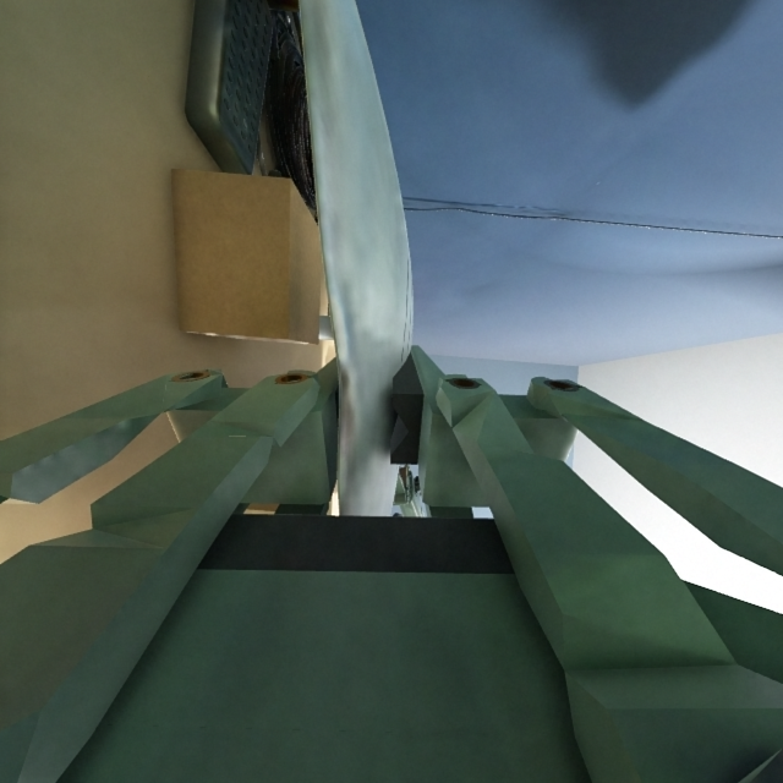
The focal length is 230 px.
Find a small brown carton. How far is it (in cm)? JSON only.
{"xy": [244, 290], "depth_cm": 15.3}
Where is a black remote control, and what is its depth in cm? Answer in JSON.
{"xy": [214, 81], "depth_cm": 14.7}
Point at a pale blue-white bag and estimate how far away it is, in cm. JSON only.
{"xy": [363, 315], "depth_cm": 4.2}
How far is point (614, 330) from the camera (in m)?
1.383
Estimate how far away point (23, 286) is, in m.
0.091
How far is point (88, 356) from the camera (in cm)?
11.2
